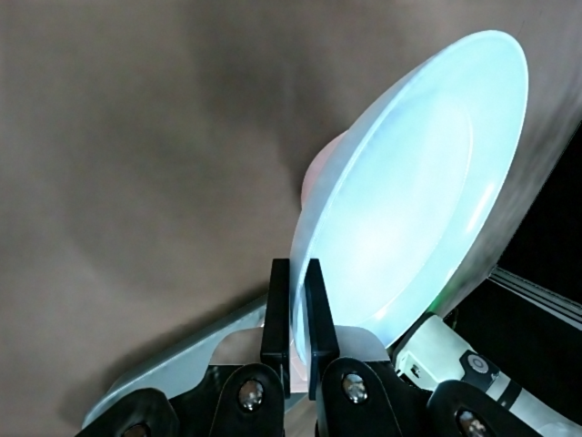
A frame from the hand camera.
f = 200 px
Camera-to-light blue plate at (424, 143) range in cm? 10 cm
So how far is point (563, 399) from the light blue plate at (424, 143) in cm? 100 cm
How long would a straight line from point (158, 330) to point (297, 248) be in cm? 16 cm
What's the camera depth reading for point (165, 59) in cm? 10 cm
